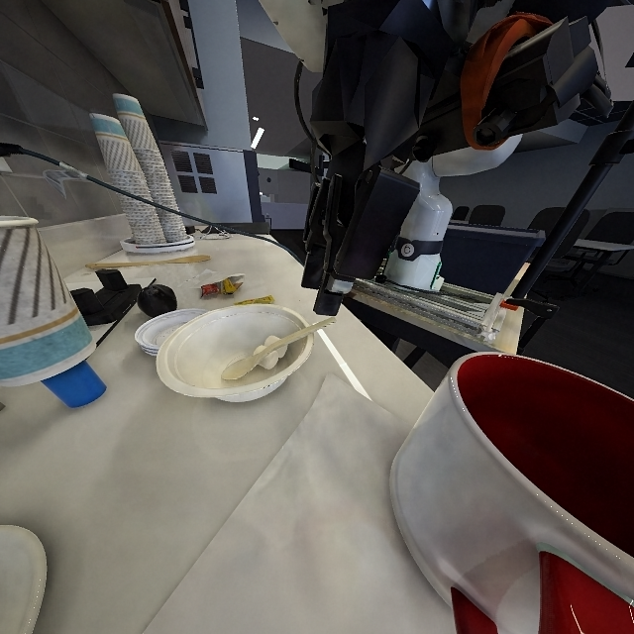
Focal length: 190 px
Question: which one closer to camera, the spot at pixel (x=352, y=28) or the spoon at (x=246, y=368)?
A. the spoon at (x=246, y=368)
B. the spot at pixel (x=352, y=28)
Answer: B

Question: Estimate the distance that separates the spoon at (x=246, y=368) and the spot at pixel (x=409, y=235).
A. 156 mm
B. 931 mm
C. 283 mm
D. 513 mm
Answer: D

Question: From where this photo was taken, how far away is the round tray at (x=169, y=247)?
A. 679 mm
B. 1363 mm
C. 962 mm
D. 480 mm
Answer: A

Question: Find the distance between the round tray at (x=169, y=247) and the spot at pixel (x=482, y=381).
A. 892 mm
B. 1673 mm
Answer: A

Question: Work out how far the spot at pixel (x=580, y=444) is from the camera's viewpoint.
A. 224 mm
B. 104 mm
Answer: B

